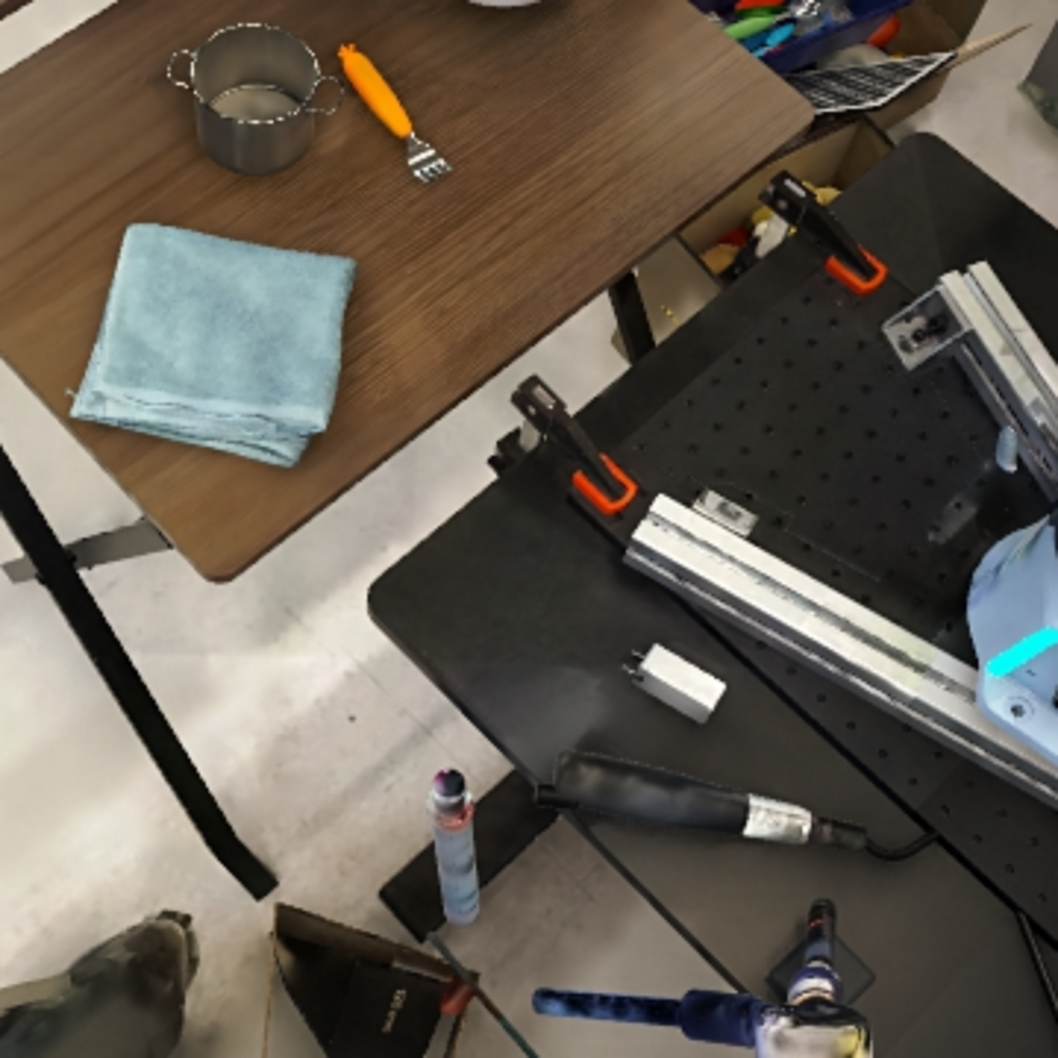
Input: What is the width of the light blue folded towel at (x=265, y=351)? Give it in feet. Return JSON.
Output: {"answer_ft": 0.6}
